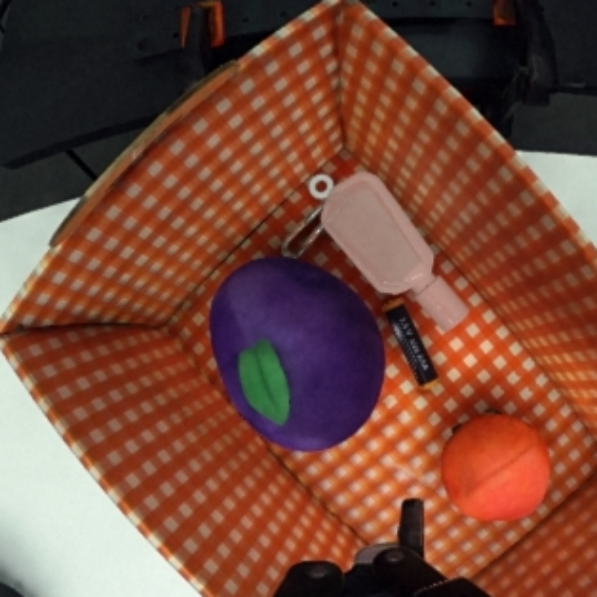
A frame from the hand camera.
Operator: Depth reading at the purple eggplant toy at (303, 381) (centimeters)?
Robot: 17.5
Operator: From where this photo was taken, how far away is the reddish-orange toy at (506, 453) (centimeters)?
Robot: 18.0
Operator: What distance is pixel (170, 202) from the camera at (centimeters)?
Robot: 19.3
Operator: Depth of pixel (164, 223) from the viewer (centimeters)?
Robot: 19.9
